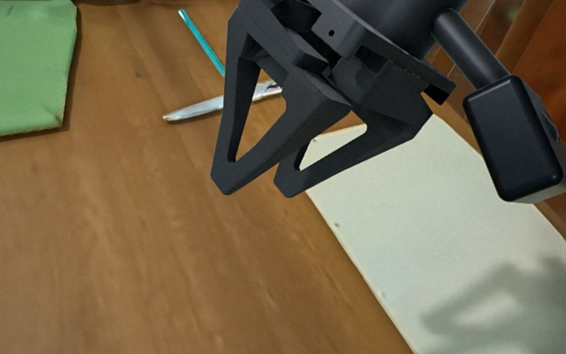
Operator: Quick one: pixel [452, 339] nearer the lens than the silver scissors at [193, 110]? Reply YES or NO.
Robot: YES
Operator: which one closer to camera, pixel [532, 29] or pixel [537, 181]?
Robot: Between pixel [532, 29] and pixel [537, 181], the lens is nearest to pixel [537, 181].
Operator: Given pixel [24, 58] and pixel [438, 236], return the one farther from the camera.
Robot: Between pixel [24, 58] and pixel [438, 236], the object deeper in the scene is pixel [24, 58].
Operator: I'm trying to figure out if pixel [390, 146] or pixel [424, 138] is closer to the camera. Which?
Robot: When pixel [390, 146] and pixel [424, 138] are compared by distance to the camera, the closer is pixel [390, 146].
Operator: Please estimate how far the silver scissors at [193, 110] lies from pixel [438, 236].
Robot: The estimated distance from pixel [438, 236] to the silver scissors at [193, 110] is 9.6 inches.
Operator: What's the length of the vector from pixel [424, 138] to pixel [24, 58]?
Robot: distance from pixel [424, 138] to pixel [24, 58] is roughly 15.0 inches
